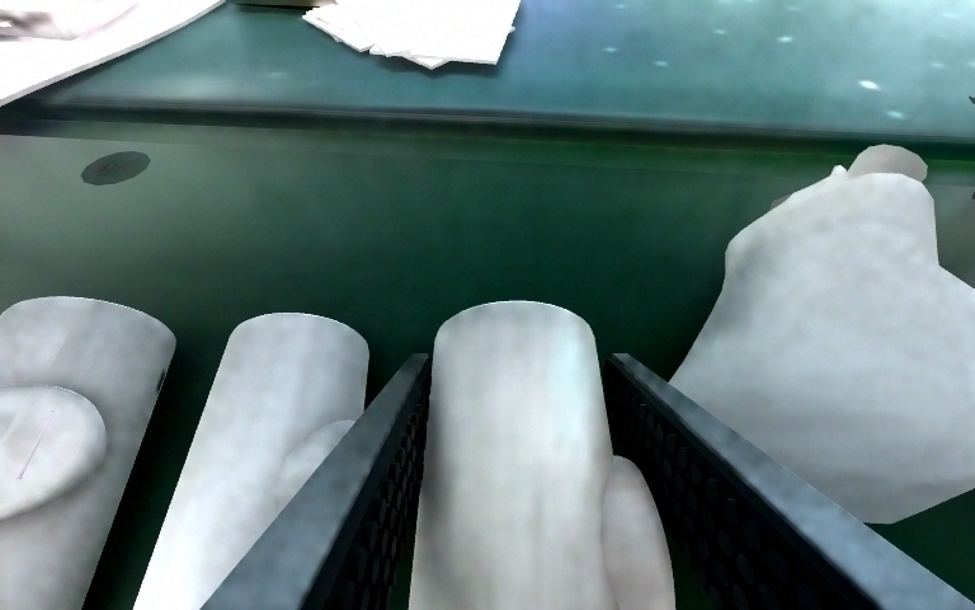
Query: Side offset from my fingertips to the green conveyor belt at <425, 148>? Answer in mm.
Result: 51 mm to the left
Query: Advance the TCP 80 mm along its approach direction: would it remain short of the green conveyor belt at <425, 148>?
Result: Yes
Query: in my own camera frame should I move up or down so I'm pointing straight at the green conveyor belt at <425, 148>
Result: Up
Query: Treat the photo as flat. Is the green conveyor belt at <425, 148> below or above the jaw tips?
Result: Above
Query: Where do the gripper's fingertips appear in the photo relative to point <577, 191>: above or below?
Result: Below
